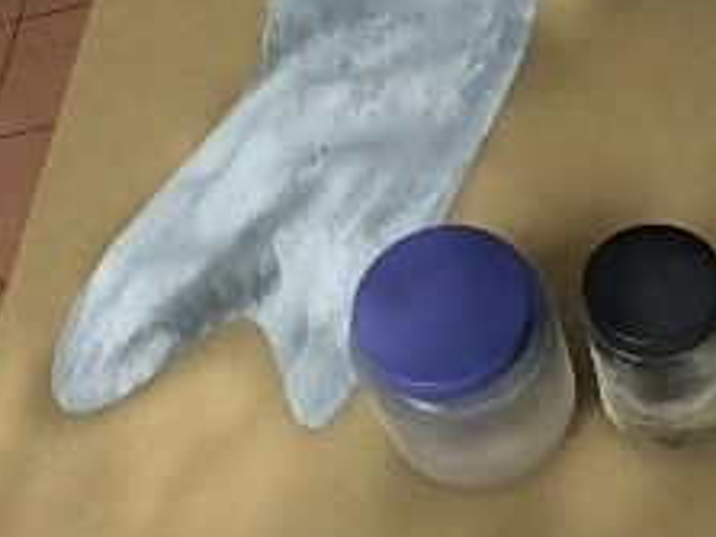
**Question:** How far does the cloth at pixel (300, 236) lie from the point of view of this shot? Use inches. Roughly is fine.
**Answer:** 21in

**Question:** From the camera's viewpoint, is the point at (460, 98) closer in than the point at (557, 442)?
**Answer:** No

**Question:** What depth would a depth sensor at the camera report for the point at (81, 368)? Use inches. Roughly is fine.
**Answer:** 21in

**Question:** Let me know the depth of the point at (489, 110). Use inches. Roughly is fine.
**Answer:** 22in

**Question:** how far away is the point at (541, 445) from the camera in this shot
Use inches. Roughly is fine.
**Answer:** 17in

